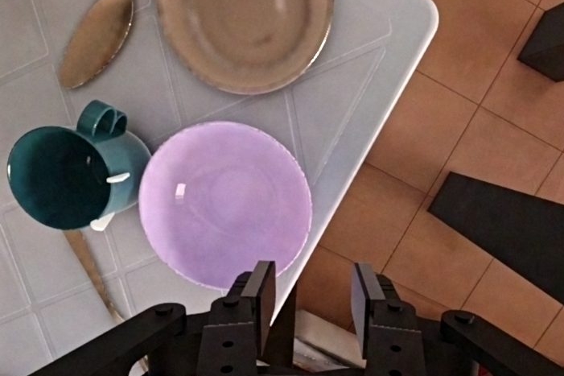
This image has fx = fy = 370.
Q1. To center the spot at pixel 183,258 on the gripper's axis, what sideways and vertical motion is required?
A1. 12.7 centimetres to the left, 5.8 centimetres down

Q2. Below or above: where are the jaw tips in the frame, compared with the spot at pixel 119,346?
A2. above

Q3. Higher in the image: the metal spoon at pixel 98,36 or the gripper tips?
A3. the metal spoon at pixel 98,36

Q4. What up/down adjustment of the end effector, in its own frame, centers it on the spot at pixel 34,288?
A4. 11.2 centimetres down

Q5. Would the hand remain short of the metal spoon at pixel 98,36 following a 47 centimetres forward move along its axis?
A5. no

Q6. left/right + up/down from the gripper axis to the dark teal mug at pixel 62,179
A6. 23.7 centimetres to the left, 1.6 centimetres up

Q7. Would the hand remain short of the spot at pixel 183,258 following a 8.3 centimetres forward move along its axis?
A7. yes

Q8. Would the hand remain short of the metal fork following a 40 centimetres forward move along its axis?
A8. no

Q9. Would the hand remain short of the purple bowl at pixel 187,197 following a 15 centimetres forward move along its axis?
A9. yes

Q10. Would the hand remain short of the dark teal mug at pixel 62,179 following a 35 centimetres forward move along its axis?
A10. no

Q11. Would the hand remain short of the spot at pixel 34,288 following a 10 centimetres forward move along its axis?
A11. yes

